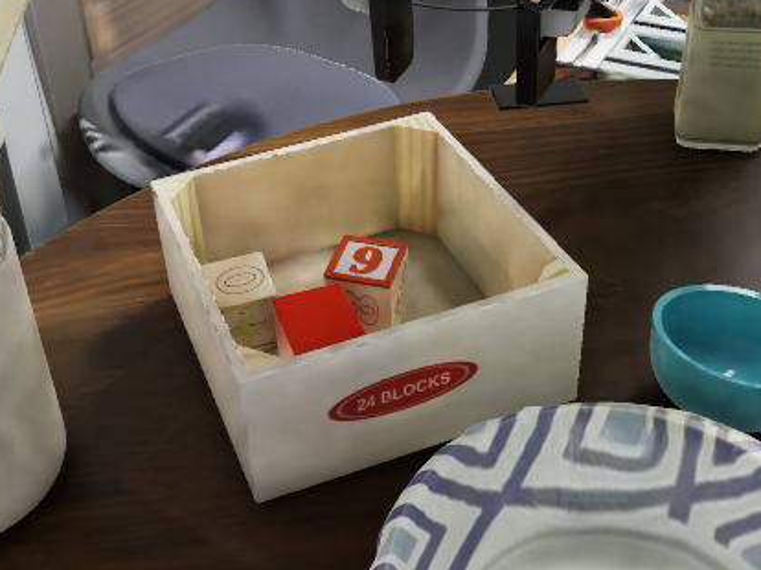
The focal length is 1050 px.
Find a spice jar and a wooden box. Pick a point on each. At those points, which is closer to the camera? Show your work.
Spice jar: pixel (734, 46), depth ≈ 50.4 cm
Wooden box: pixel (458, 322), depth ≈ 36.1 cm
Compare the depths: 36.1 < 50.4
Answer: wooden box
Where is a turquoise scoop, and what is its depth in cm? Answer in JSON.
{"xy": [734, 339], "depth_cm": 40.8}
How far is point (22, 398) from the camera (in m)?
0.357
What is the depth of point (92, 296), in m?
0.484
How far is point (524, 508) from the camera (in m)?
0.346
